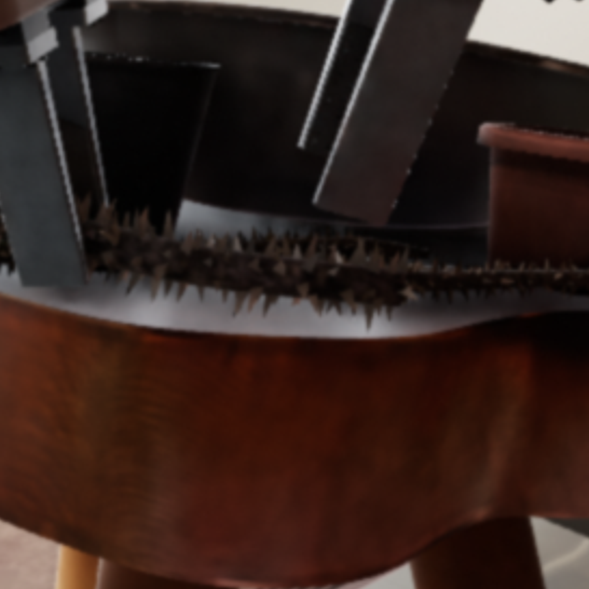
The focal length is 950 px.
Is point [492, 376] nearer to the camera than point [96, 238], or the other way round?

Point [96, 238].

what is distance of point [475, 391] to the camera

21.6 in.

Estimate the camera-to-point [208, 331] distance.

18.7 in.

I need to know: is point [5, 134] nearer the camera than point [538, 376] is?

Yes.

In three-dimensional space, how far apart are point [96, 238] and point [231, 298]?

7.6 in.

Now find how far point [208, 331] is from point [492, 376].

7.2 in.

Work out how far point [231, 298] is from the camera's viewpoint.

21.3 in.

